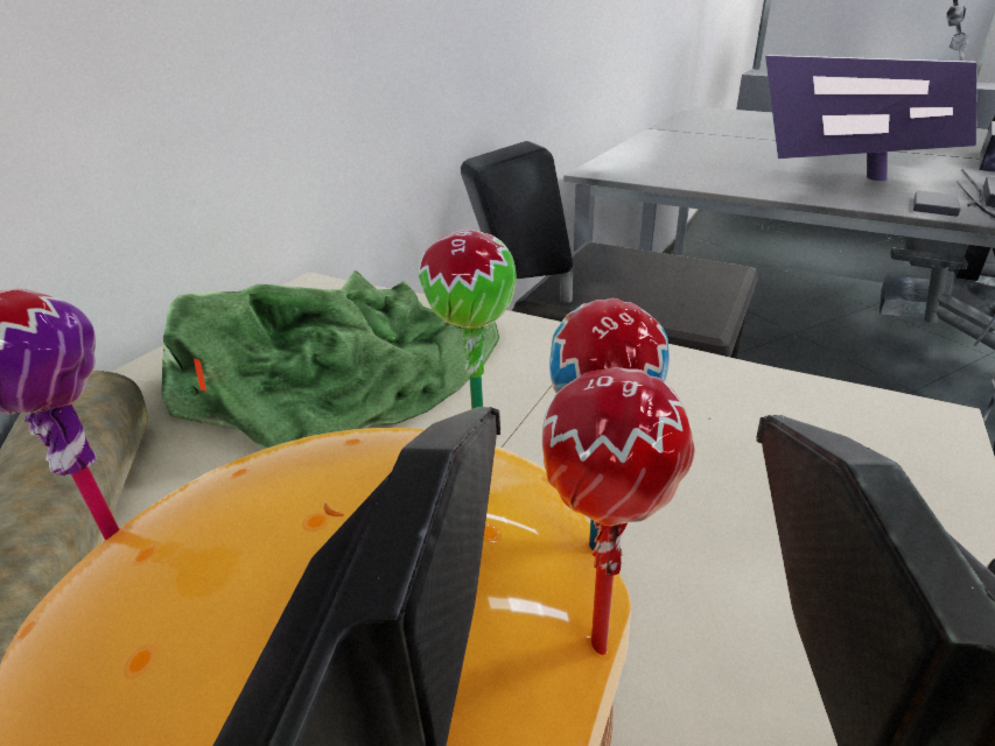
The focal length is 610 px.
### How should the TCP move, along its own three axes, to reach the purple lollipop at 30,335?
4.8 in left, 0.1 in up and 0.8 in forward to get there.

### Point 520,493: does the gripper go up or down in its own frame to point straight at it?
For pointing at point 520,493, the required vertical shift in the gripper's own frame is down.

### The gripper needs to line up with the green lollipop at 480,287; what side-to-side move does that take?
1.4 in left or so.

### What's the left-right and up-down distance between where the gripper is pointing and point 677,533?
That's 2.4 in right and 10.3 in down.

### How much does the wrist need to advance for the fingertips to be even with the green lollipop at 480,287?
2.5 in in the pointing direction.

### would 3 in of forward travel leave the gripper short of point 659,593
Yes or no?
Yes

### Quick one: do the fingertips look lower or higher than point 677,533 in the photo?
The fingertips are higher in the photo.

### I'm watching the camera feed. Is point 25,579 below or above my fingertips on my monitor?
In the image, point 25,579 is below the fingertips.

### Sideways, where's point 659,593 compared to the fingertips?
About 1.7 in right, I think.

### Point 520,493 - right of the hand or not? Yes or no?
No

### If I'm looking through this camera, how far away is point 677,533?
Maybe 17.4 in.

